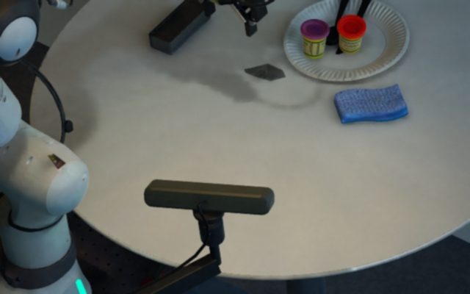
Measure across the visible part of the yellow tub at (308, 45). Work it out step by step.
Real size ~ 3.9 cm
Edge pixels: (302, 46), (324, 48)
Apparent size = sqrt((324 - 302)**2 + (48 - 46)**2) = 22 px
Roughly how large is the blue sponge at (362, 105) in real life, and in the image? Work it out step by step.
Real size ~ 11.7 cm
Edge pixels: (336, 108), (404, 101)
Apparent size = sqrt((404 - 336)**2 + (108 - 101)**2) = 68 px
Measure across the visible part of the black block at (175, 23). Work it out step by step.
Real size ~ 5.8 cm
Edge pixels: (168, 16), (189, 38)
Apparent size = sqrt((189 - 168)**2 + (38 - 16)**2) = 30 px
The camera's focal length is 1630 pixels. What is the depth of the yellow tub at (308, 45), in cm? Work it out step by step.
Distance = focal length * real size / apparent size = 1630 * 3.9 / 22 = 289.0 cm
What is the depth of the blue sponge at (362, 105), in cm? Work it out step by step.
Distance = focal length * real size / apparent size = 1630 * 11.7 / 68 = 280.5 cm
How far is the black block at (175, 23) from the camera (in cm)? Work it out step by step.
Distance = focal length * real size / apparent size = 1630 * 5.8 / 30 = 315.1 cm
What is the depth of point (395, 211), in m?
2.628
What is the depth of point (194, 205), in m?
2.190
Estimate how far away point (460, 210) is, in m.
2.616
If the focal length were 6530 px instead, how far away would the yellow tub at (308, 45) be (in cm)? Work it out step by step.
Distance = focal length * real size / apparent size = 6530 * 3.9 / 22 = 1157.6 cm
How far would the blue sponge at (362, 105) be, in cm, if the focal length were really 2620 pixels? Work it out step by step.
Distance = focal length * real size / apparent size = 2620 * 11.7 / 68 = 450.8 cm
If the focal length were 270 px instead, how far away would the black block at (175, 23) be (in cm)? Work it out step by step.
Distance = focal length * real size / apparent size = 270 * 5.8 / 30 = 52.2 cm
